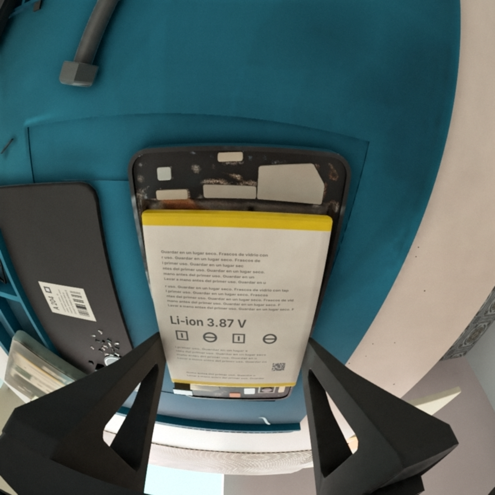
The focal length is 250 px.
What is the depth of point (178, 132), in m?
0.076
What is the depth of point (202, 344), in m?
0.100
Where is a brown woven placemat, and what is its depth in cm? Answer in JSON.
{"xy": [221, 459], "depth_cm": 31.4}
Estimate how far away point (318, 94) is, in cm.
6.9
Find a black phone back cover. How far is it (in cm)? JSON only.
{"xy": [67, 256], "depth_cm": 9.6}
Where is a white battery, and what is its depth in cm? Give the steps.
Pixel: (235, 305)
Opposite edges: (153, 302), (316, 302)
Size in the image = 316 − 153 = 163 px
Physical size ≈ 6.4 cm
Depth = focal length × physical size / size in the image = 250 × 6.4 / 163 = 9.8 cm
